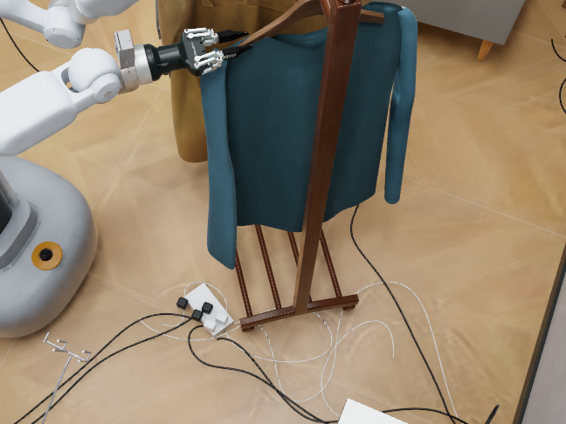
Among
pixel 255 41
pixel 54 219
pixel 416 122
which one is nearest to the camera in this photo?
pixel 255 41

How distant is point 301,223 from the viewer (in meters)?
1.941

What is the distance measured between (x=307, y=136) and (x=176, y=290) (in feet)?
3.467

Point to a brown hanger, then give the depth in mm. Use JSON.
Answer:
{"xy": [305, 9], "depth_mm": 1406}

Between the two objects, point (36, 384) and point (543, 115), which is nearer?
point (36, 384)

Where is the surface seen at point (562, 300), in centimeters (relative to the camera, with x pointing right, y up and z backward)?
(89.3, -28.4, -244.2)

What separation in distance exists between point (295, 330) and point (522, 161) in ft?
3.479

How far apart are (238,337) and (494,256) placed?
92.9cm

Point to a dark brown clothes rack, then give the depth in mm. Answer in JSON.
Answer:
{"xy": [335, 70], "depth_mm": 1297}

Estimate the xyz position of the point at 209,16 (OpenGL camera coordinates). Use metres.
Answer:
(-0.186, 0.491, -1.909)

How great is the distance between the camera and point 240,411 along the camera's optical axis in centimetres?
237.9

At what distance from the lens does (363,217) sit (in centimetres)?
269.2

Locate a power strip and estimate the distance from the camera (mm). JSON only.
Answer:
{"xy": [210, 309], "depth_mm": 2467}

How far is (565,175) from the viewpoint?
109.94 inches

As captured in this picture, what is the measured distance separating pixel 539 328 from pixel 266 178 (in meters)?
1.233

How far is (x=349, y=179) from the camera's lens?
1.911 meters

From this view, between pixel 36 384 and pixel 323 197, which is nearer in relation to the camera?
pixel 323 197

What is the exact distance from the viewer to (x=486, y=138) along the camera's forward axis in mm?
2852

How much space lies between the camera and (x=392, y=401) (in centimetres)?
241.0

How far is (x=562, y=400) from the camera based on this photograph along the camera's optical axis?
2026 millimetres
